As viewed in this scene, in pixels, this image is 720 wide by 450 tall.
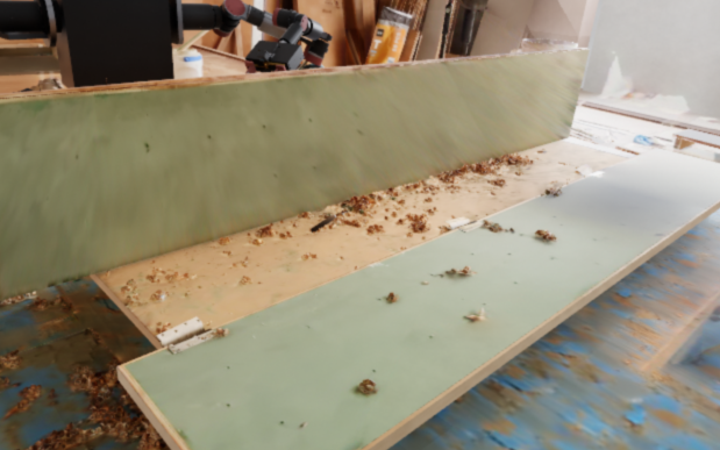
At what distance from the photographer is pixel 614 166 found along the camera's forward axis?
222.1cm

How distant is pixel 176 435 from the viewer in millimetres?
835

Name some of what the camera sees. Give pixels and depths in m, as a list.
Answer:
- green hinged door (296, 351): 1.034 m

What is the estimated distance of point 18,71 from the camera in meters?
2.360

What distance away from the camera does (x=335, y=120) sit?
1.645 m

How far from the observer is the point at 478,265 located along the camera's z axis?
138.8 cm

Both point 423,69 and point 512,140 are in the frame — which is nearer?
point 423,69

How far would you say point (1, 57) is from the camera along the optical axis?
2.624 metres

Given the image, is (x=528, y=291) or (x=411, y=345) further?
(x=528, y=291)

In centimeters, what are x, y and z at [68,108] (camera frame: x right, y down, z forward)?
(-59.3, -23.6, 113.6)

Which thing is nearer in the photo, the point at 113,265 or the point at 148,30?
the point at 113,265

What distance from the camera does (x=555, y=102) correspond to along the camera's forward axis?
2.520 m

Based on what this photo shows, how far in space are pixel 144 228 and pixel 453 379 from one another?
2.668 ft

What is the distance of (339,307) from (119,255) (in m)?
0.555

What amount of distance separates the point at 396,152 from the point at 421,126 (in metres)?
0.141

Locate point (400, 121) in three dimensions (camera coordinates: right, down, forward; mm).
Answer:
(134, -341, 1846)

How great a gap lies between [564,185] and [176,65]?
173.9 cm

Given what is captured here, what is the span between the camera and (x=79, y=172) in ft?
3.919
